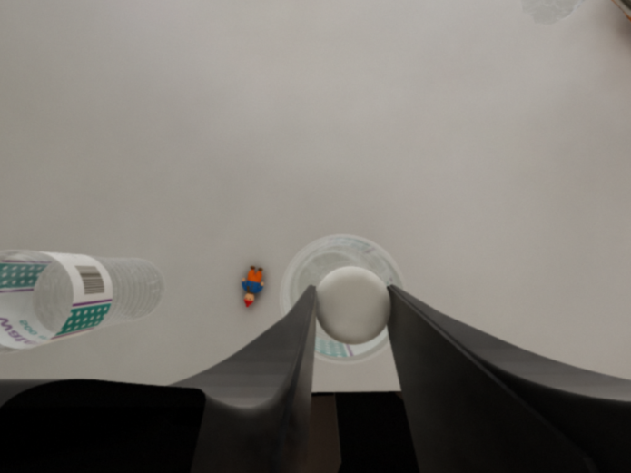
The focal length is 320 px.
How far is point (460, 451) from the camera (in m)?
0.065
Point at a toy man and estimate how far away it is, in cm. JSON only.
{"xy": [253, 283], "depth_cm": 33.9}
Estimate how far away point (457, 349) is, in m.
0.065
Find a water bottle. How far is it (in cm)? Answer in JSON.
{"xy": [123, 290], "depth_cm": 26.7}
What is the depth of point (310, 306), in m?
0.095
